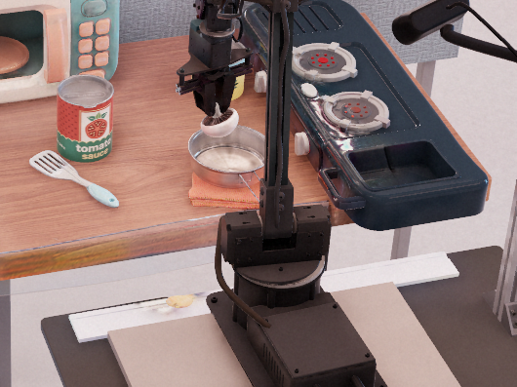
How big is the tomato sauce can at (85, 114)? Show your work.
True size ≈ 10.4 cm
Edges: (85, 74), (85, 162)
Size in the image = 162 - 74 = 88 px
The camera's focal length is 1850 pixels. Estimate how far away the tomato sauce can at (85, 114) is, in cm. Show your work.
Depth = focal length · true size / size in the image = 1850 · 10.4 / 88 = 218.6 cm
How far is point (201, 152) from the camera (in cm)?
216.7
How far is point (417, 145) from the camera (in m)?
2.150
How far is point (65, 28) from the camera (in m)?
2.198
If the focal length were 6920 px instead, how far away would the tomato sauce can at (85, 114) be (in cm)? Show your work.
Depth = focal length · true size / size in the image = 6920 · 10.4 / 88 = 817.8 cm
